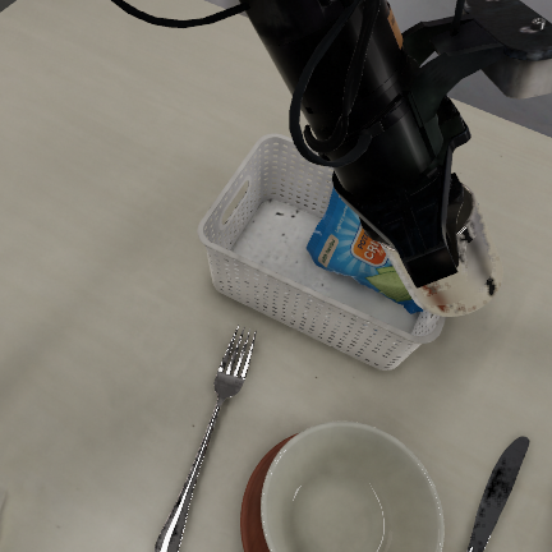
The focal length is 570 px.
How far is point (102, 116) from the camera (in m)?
0.685
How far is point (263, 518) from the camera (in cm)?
39.4
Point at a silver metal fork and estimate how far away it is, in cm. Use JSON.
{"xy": [178, 520], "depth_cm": 45.2}
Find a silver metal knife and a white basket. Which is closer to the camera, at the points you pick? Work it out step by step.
Silver metal knife: pixel (501, 472), depth ≈ 47.4 cm
White basket: pixel (254, 258), depth ≈ 58.1 cm
Comparison: 47.4 < 58.1
Closer: silver metal knife
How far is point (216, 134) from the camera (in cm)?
67.1
